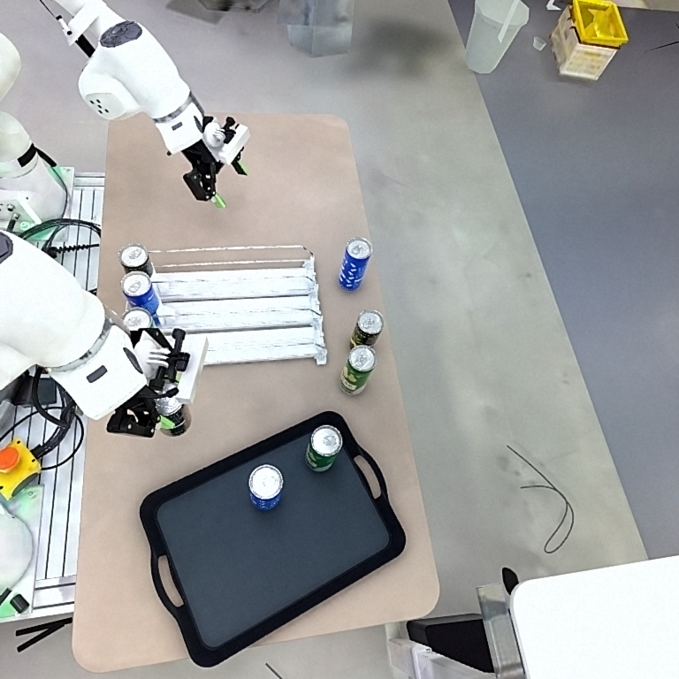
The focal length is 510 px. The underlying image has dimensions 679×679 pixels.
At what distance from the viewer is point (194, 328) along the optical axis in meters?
1.031

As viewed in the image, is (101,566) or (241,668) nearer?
(101,566)

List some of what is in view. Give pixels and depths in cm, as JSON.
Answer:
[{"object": "blue water can", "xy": [362, 251], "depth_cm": 102.6}, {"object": "black serving tray", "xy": [340, 540], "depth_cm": 90.0}, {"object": "green soda can", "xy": [316, 458], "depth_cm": 86.2}, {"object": "black soda can", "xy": [366, 325], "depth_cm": 97.3}, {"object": "white can dispenser rack", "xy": [251, 317], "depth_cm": 106.0}]

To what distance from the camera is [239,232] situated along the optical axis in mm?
1161

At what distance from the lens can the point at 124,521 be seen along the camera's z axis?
0.870m

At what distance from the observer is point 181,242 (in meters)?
1.127

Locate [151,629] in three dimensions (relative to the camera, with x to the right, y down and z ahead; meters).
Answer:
(-0.299, 0.460, 0.808)

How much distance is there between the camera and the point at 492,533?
1855 mm

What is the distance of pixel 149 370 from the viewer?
0.561m

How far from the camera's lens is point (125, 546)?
853mm

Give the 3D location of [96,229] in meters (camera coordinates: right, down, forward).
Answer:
(-0.601, -0.273, 1.260)

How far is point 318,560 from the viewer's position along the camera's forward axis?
882mm

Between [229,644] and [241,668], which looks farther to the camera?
[241,668]

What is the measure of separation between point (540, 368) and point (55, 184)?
1890mm

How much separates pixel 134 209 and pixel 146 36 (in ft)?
1.376

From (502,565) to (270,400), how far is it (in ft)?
4.210

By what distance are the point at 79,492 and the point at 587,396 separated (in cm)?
194.8

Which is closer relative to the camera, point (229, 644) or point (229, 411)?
point (229, 644)
